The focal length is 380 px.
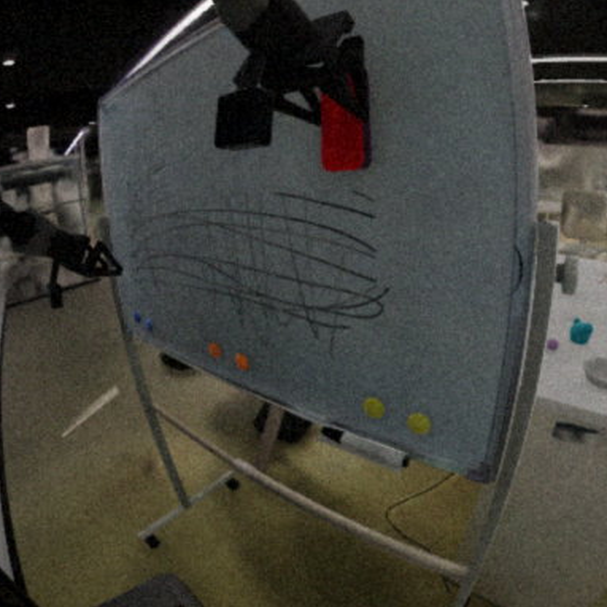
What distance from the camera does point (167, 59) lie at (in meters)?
0.52

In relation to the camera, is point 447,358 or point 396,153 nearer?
point 396,153

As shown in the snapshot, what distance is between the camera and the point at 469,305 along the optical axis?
1.085 ft

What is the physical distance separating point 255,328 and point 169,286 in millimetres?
239

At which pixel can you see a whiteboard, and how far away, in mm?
[299,267], 456 mm

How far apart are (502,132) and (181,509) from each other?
1350 millimetres

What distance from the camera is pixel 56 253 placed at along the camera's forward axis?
1.840ft

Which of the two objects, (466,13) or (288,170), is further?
(288,170)

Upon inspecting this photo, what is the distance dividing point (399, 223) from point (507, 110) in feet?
0.49

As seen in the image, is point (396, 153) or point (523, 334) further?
point (396, 153)

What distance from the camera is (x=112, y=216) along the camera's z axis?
31.27 inches

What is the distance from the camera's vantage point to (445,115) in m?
0.29

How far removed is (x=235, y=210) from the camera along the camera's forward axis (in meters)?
0.50

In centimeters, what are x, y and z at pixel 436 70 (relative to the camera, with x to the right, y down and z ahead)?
(11.7, -20.9, 27.9)

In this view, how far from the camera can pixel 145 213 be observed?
67.7cm

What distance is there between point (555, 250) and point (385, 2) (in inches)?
11.23

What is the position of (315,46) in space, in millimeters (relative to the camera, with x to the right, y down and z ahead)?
(6, -192, 238)

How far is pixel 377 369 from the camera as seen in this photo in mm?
424

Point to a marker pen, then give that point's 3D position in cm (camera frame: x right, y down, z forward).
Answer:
(367,448), at (7.8, 18.2, 44.3)
